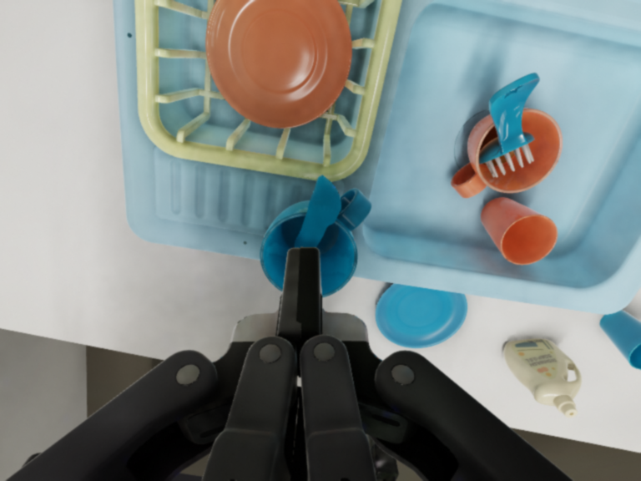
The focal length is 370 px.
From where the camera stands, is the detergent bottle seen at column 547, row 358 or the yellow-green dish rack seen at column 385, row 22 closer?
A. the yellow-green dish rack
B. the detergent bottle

A

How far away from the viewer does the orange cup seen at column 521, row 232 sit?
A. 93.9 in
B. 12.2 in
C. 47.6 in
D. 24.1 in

B

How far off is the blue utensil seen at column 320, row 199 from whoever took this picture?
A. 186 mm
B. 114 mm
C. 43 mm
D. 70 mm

A

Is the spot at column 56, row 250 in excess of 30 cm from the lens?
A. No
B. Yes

B

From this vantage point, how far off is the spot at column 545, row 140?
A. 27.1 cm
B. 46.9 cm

A

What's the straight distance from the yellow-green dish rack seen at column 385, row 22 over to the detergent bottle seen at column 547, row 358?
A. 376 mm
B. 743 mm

A

